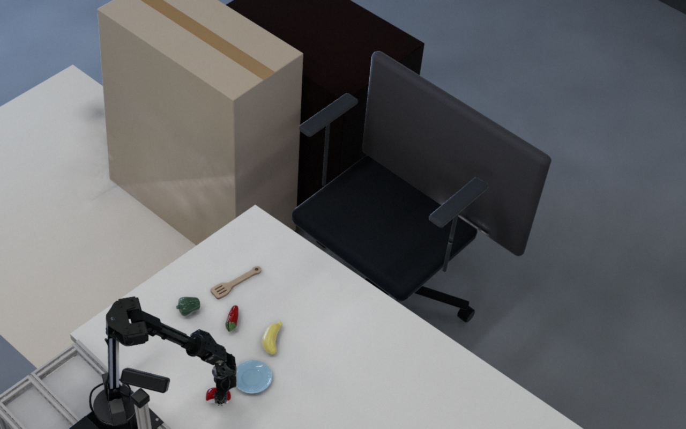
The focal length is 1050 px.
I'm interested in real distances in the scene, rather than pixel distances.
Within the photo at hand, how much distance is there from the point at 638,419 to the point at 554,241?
2.477 feet

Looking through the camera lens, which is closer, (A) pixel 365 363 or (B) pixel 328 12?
(A) pixel 365 363

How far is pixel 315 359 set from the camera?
2564 millimetres

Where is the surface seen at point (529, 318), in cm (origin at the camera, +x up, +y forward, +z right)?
(-35.6, 360.7, 63.7)

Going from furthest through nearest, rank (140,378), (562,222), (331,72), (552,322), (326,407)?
1. (562,222)
2. (552,322)
3. (331,72)
4. (326,407)
5. (140,378)

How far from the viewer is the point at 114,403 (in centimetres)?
227.5

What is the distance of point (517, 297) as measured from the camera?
144.25 inches

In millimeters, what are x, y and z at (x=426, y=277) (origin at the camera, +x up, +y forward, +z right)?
(-189, 3164, 252)

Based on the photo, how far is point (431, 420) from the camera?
8.106ft

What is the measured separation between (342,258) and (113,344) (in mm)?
1158

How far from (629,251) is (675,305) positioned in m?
0.267

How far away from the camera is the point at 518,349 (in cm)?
351.8

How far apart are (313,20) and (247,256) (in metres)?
1.062

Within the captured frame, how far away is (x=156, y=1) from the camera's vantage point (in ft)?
10.898

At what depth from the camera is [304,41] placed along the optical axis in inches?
134.76

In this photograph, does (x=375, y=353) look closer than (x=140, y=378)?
No

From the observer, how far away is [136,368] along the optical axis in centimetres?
251.6

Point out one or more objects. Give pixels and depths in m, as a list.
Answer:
- blue plate (259, 372): 2.525 m
- yellow banana (270, 330): 2.575 m
- brown wooden spatula (218, 291): 2.679 m
